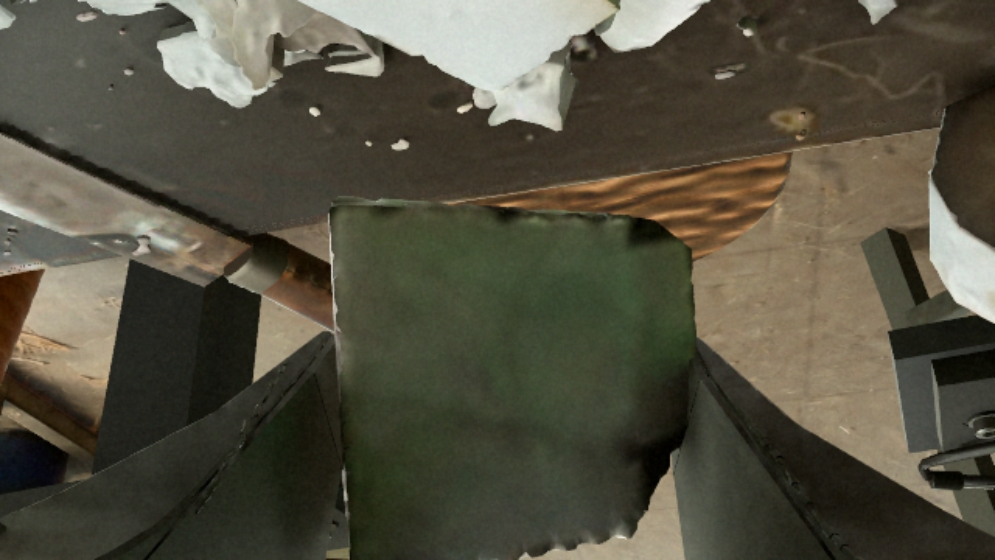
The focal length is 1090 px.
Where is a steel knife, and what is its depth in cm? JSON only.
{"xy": [30, 182], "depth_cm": 28.6}
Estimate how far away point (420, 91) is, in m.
0.26
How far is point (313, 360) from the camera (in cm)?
13.4
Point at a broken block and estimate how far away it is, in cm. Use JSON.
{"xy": [507, 346], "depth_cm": 13.0}
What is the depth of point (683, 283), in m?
0.14
